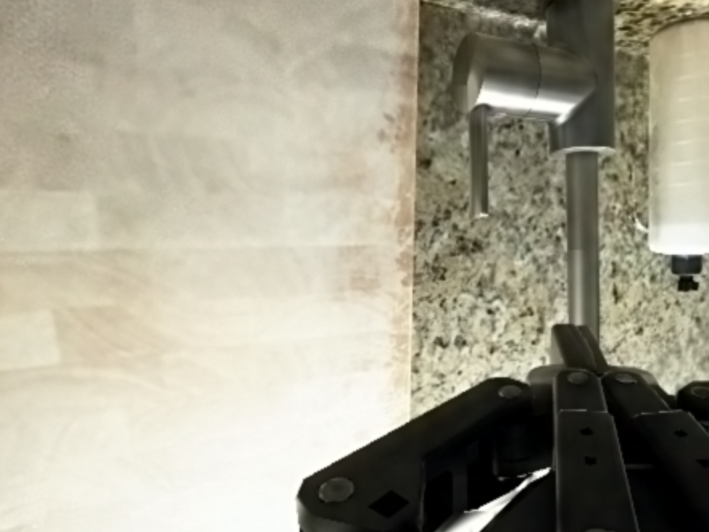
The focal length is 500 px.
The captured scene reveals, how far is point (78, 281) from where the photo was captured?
0.260m

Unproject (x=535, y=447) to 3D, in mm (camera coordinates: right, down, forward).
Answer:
(45, 43, 107)

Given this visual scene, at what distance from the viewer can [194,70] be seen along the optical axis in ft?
0.835

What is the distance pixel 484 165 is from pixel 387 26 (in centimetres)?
9.2

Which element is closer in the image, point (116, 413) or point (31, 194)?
point (31, 194)

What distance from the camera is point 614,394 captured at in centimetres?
10.2

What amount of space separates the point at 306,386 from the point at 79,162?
14.6 cm

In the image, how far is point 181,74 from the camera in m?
0.254

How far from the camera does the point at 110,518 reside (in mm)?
284

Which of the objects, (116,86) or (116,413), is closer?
(116,86)

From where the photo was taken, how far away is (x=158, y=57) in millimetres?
251

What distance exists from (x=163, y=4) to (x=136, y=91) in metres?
0.038

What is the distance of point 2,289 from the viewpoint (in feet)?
0.836

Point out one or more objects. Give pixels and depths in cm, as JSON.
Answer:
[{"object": "tap lever handle", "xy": [490, 83], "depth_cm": 29.4}, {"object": "white soap bottle", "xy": [692, 76], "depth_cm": 33.0}, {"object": "tap faucet", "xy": [569, 99], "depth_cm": 30.8}]

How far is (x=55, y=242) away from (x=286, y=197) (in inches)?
3.74

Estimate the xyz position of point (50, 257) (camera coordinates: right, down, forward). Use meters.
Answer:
(-0.116, 0.000, 0.256)

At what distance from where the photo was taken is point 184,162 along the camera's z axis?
0.261 m
